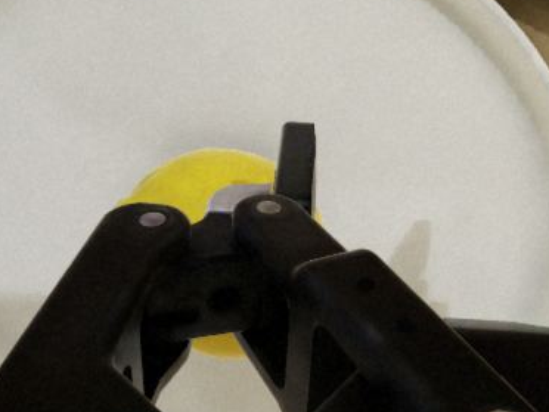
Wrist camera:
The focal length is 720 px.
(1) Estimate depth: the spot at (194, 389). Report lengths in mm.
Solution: 326 mm
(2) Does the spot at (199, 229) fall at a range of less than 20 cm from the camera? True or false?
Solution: True
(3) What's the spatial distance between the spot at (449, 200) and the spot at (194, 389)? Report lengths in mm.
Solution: 144 mm
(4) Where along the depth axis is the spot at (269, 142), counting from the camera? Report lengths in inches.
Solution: 10.3 in
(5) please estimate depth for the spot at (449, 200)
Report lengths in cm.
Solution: 26.6 cm
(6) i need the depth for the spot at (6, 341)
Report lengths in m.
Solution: 0.320 m
